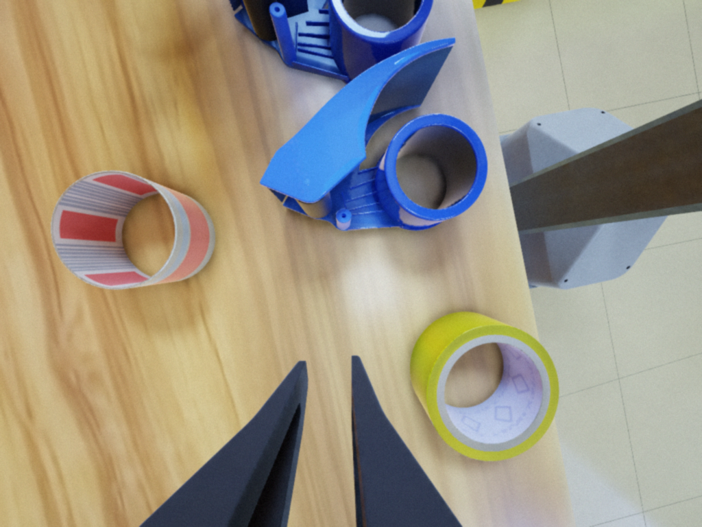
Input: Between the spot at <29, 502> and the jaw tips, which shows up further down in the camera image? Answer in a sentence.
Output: In the camera image, the spot at <29, 502> appears further down.
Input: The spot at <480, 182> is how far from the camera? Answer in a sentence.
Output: The camera is separated from the spot at <480, 182> by 15.9 cm.
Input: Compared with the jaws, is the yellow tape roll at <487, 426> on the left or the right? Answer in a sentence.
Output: In this image, the yellow tape roll at <487, 426> sits on the gripper's right.
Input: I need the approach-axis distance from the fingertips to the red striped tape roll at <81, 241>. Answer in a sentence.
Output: The remaining forward travel before the fingers are even with the red striped tape roll at <81, 241> is 8.5 cm.
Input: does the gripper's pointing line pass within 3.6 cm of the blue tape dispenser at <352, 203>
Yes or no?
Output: No.
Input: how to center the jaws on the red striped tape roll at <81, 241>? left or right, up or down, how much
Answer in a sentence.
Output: To aim the arm at the red striped tape roll at <81, 241>, jog it 18.3 cm to the left and 2.7 cm up.
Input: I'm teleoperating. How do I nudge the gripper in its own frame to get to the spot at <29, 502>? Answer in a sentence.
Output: To touch the spot at <29, 502>, the robot must shift its gripper 26.8 cm to the left, 18.8 cm down and 2.0 cm forward.
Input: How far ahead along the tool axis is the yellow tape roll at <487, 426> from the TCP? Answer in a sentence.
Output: The yellow tape roll at <487, 426> lies ahead of the gripper tips, along the gripper axis, by 4.3 cm.
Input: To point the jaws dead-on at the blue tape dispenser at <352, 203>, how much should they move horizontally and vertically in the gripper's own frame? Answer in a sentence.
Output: To center the blue tape dispenser at <352, 203> on the tool axis, the gripper moves 1.0 cm to the right and 4.5 cm up.
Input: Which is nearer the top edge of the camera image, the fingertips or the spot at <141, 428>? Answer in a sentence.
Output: The fingertips are closer to the top edge than the spot at <141, 428>.
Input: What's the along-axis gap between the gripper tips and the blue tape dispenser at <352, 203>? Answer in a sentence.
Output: Only counting the approach direction, the blue tape dispenser at <352, 203> is forward of the fingertip plane by 13.1 cm.
